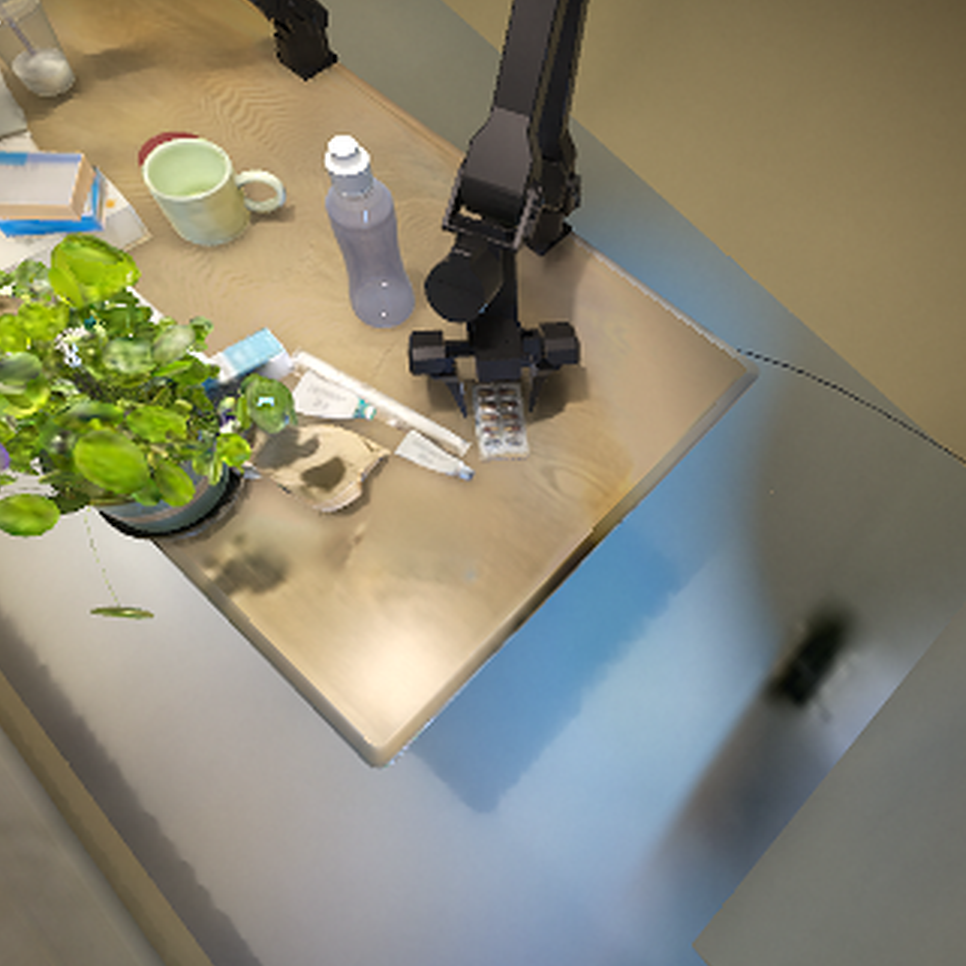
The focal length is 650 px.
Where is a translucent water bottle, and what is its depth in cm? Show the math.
Position in the image: (386, 281)
Opposite edges: (343, 262), (399, 248)
Apparent span = sqrt((399 - 343)**2 + (262 - 248)**2) = 58 px
True span ~ 6.4 cm
Depth = focal length * true span / apparent span = 650 * 6.4 / 58 = 71.7 cm
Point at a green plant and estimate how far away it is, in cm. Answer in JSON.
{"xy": [142, 464], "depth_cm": 46.3}
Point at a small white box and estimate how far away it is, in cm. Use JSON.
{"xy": [1, 185], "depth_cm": 72.0}
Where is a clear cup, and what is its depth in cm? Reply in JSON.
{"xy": [40, 58], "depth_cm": 85.9}
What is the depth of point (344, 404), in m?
0.759
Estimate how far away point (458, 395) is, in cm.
74.4
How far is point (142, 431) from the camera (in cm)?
52.5
